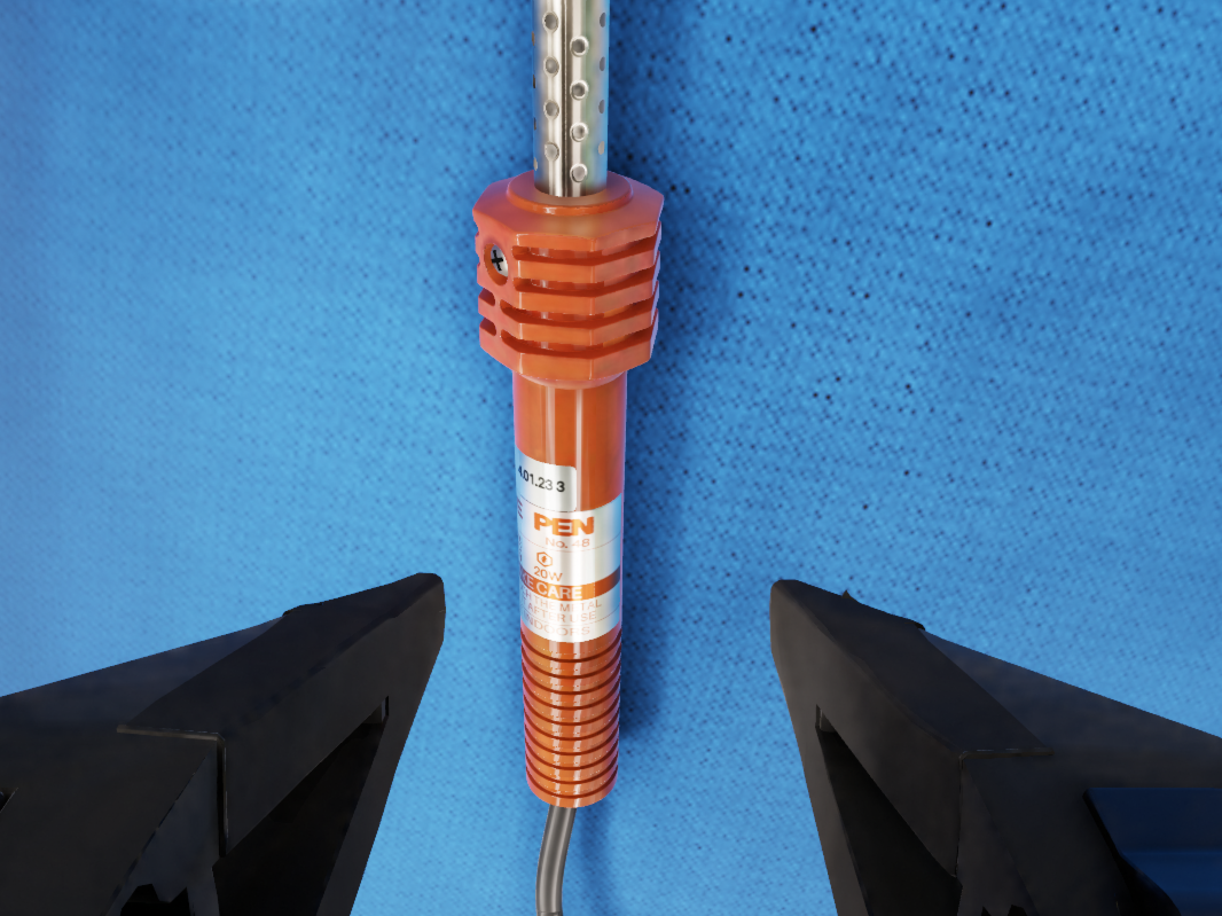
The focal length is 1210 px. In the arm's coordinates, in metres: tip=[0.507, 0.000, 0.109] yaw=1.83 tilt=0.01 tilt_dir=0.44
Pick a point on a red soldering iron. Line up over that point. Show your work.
Red soldering iron: at (549, 261)
Going straight down, the gripper lands at: (614, 497)
Offset right in the picture: about -0.009 m
Offset up in the picture: about 0.042 m
Picture right, in the arm's axes = (cos(yaw), sin(yaw)) = (cos(1.83), sin(1.83)) = (-0.256, 0.967)
Picture up, in the arm's axes = (-sin(yaw), cos(yaw)) = (-0.967, -0.256)
Move = offset right * picture right + offset up * picture up = -0.009 * (-0.256, 0.967) + 0.042 * (-0.967, -0.256) = (-0.038, -0.019) m
New position = tip + move = (0.507, 0.000) + (-0.038, -0.019) = (0.469, -0.019) m
Length of the move = sqrt((-0.038)^2 + (-0.019)^2) = 0.042 m
Lined up before moving (within 0.02 m)? 0.042 >= 0.02, so no
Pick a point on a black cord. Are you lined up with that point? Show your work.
Black cord: at (549, 881)
Going straight down, the gripper lands at: (614, 497)
Offset right in the picture: about -0.012 m
Offset up in the picture: about -0.087 m
Picture right, in the arm's axes = (cos(yaw), sin(yaw)) = (cos(1.83), sin(1.83)) = (-0.256, 0.967)
Picture up, in the arm's axes = (-sin(yaw), cos(yaw)) = (-0.967, -0.256)
Move = offset right * picture right + offset up * picture up = -0.012 * (-0.256, 0.967) + (-0.087) * (-0.967, -0.256) = (0.087, 0.011) m
New position = tip + move = (0.507, 0.000) + (0.087, 0.011) = (0.594, 0.011) m
Length of the move = sqrt(0.087^2 + 0.011^2) = 0.088 m
Lined up (within 0.02 m)? 0.088 >= 0.02, so no
